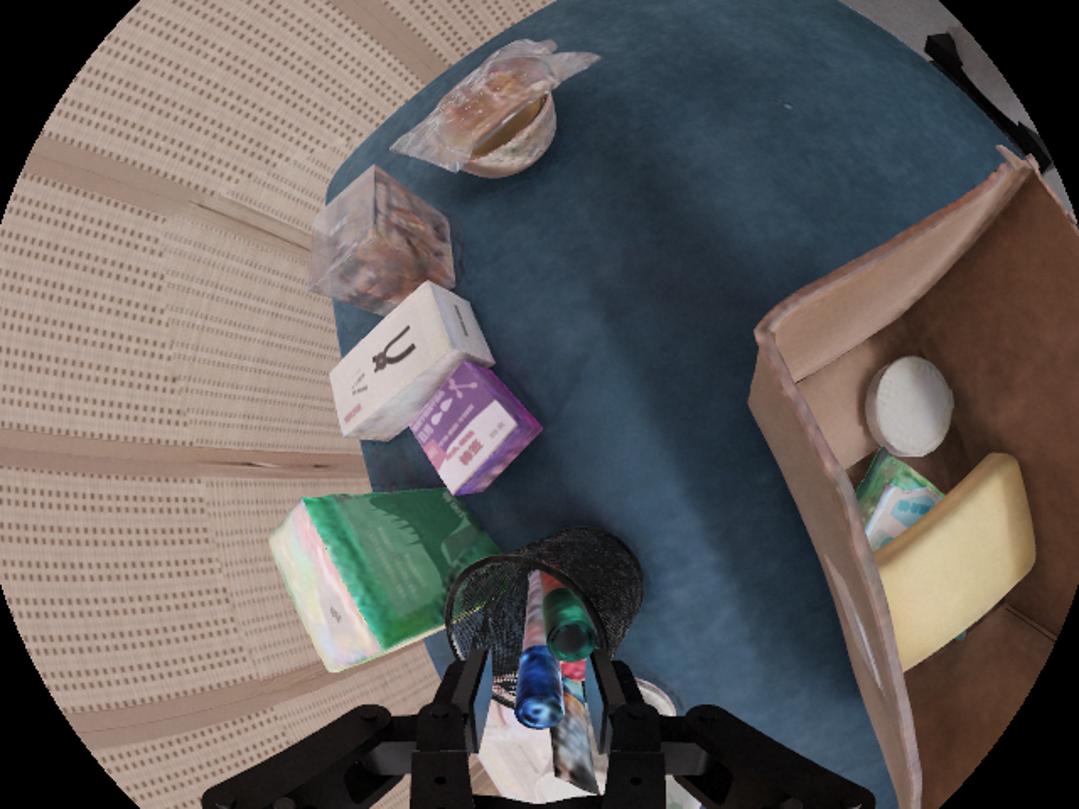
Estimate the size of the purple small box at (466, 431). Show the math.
True size ≈ 7.5 cm
Opposite edges: (434, 466), (508, 389)
Size in the image = sqrt((508 - 434)^2 + (466 - 389)^2) = 107 px
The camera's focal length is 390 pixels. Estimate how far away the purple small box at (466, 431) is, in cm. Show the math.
Distance from the camera = focal length * true size / size in the image = 390 * 7.5 / 107 = 27.3 cm
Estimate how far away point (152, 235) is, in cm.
41.7
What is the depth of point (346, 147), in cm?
64.5
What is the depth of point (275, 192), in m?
0.597
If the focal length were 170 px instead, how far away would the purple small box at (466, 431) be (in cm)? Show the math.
Distance from the camera = focal length * true size / size in the image = 170 * 7.5 / 107 = 11.9 cm
